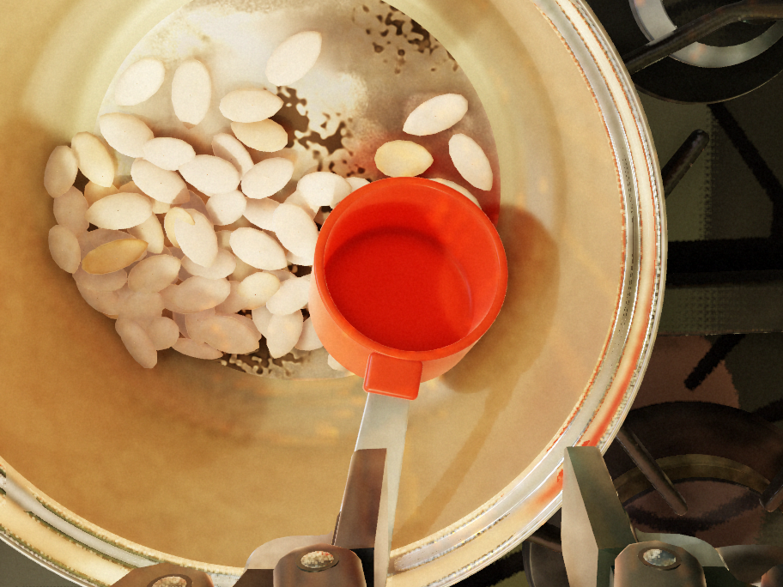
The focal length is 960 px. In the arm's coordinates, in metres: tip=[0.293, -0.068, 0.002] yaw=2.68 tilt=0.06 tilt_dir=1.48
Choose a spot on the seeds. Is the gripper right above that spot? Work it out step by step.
Seeds: at (225, 170)
Where the gripper would land: (459, 349)
Gap right in the image ≈ -0.066 m
Gap up in the image ≈ 0.038 m
Image right, in the arm's axes = (cos(yaw), sin(yaw)) = (cos(2.68), sin(2.68)) = (-0.895, 0.445)
Image up, in the arm's axes = (-sin(yaw), cos(yaw)) = (-0.445, -0.895)
Move = gap right × image right + gap up × image up = -0.066 × (-0.895, 0.445) + 0.038 × (-0.445, -0.895) = (0.042, -0.063) m
New position = tip + move = (0.293, -0.068) + (0.042, -0.063) = (0.335, -0.131) m
Length of the move = √(0.042² + (-0.063)²) = 0.076 m
Lined up (within 0.02 m)? 0.076 ≥ 0.02, so no
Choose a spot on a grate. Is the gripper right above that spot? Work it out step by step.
Grate: at (771, 305)
Where the gripper would land: (459, 349)
Gap right in the image ≈ 0.113 m
Gap up in the image ≈ -0.019 m, ignoring height (the point only appears above the landing spot because of the viewpoint)
Image right, in the arm's axes = (cos(yaw), sin(yaw)) = (cos(2.68), sin(2.68)) = (-0.895, 0.445)
Image up, in the arm's axes = (-sin(yaw), cos(yaw)) = (-0.445, -0.895)
Move = gap right × image right + gap up × image up = 0.113 × (-0.895, 0.445) + (-0.019) × (-0.445, -0.895) = (-0.093, 0.067) m
New position = tip + move = (0.293, -0.068) + (-0.093, 0.067) = (0.200, -0.001) m
Length of the move = √((-0.093)² + 0.067²) = 0.115 m
Lined up (within 0.02 m)? 0.115 ≥ 0.02, so no
